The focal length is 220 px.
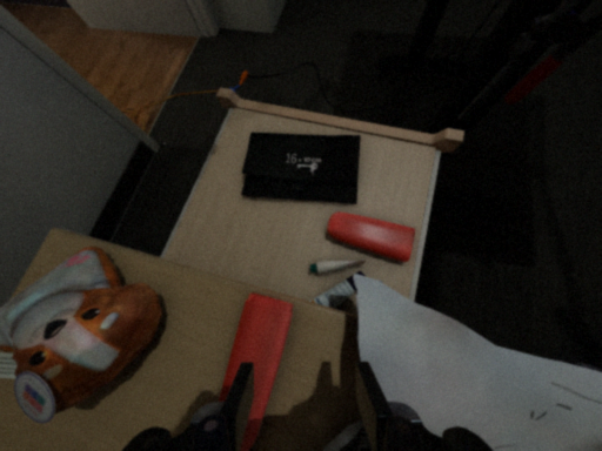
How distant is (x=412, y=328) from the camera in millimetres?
159

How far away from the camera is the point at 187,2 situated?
1275mm

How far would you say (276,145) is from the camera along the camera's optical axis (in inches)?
12.64

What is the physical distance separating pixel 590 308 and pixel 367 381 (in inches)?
52.06

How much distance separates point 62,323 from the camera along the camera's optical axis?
159 mm

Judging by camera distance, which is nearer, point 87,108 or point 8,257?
point 8,257

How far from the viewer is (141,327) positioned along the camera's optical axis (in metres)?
0.181

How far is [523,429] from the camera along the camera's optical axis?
122mm

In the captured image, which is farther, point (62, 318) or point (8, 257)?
point (8, 257)

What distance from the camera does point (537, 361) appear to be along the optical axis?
0.403ft

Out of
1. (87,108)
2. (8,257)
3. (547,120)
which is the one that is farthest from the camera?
(547,120)

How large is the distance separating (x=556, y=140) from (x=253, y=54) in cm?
170.0

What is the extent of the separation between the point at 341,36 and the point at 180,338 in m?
1.750

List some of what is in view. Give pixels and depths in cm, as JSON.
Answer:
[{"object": "orange plush puppy", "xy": [72, 308], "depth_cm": 16.7}, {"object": "black pouch", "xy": [268, 170], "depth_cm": 31.7}]

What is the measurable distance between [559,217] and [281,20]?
1.885 meters

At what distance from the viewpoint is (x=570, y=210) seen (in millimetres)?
935

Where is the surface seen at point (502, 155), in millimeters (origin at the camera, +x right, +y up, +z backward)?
(966, 335, -1032)

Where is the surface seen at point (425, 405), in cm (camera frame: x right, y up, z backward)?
(7.4, -10.8, -12.9)
